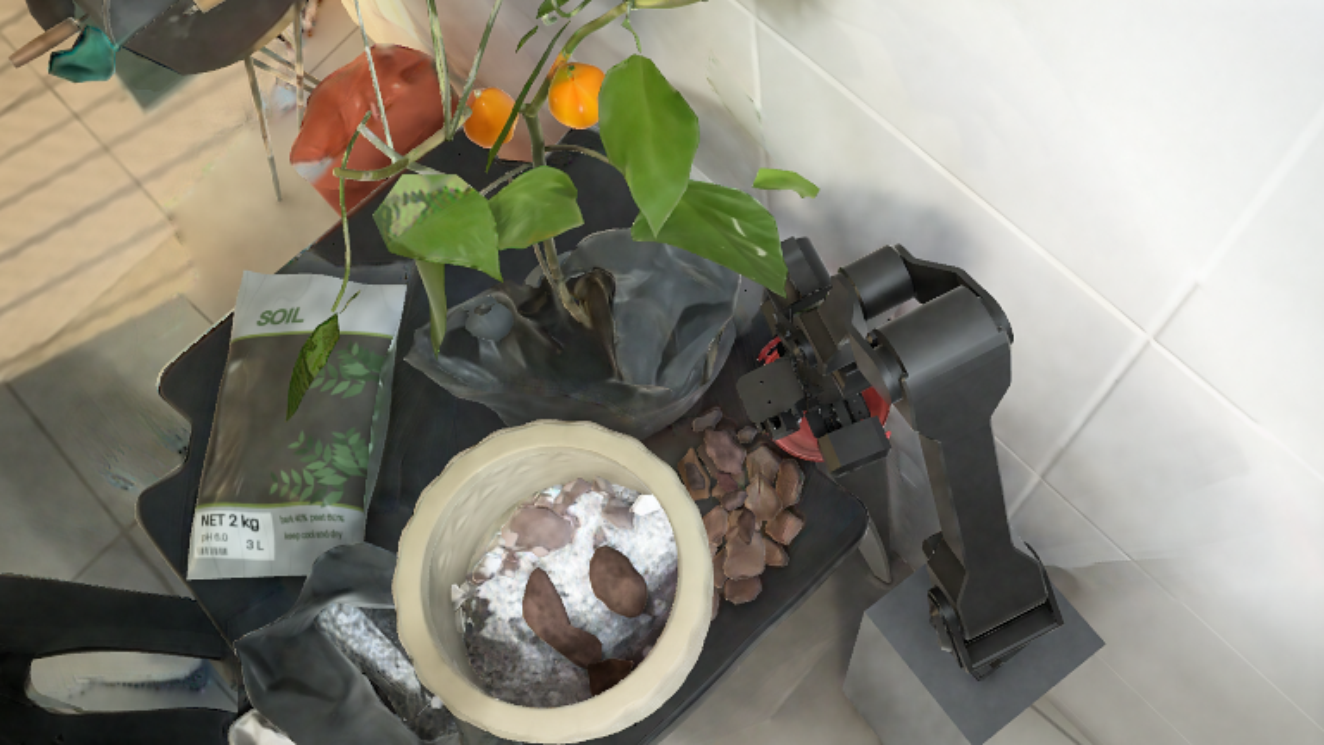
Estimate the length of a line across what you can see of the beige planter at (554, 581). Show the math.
Physical size ≈ 26.2 cm
Endpoints: (393, 581), (713, 581)
Size in pixels = 713 - 393 = 320 px
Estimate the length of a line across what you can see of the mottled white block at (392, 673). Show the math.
Physical size ≈ 9.0 cm
Endpoints: (365, 640), (422, 710)
Size in pixels = √((422 - 365)² + (710 - 640)²) = 90 px
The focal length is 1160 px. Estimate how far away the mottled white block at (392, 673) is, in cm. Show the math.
Depth = focal length × physical size / size in pixels = 1160 × 9.0 / 90 = 116.0 cm
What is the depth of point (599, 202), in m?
1.367
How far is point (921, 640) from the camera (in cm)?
97.6
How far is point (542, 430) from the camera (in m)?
0.976
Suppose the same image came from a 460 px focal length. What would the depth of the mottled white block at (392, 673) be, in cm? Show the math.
Depth = focal length × physical size / size in pixels = 460 × 9.0 / 90 = 46.0 cm
